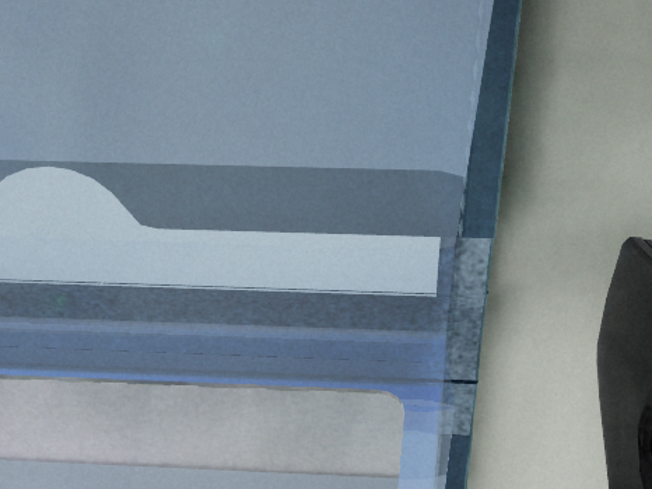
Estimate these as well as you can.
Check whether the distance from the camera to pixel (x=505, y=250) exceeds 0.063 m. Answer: Yes
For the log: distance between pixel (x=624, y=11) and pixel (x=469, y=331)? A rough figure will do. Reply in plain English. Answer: The vector from pixel (x=624, y=11) to pixel (x=469, y=331) has a length of 0.04 m.
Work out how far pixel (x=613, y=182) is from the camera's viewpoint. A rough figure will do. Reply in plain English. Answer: From where the picture was taken, pixel (x=613, y=182) is about 0.11 m away.
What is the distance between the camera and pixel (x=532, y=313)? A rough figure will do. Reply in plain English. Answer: In this image, the depth of pixel (x=532, y=313) is roughly 0.12 m.
